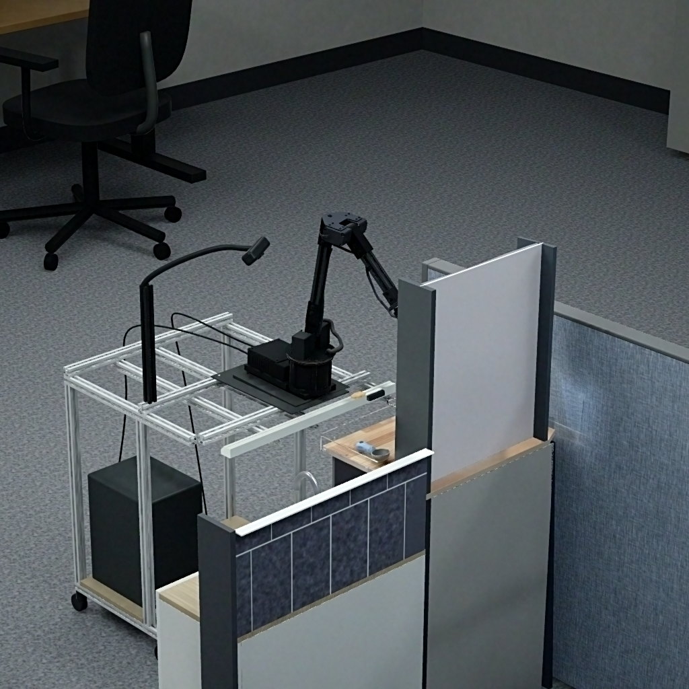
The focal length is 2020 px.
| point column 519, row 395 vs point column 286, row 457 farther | point column 286, row 457 |
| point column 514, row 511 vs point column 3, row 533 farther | point column 3, row 533 |
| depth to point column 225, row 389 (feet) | 14 |
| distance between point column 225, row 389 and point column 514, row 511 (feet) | 2 |
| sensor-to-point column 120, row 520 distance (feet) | 14 |
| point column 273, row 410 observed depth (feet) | 14 |
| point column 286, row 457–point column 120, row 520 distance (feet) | 3 |
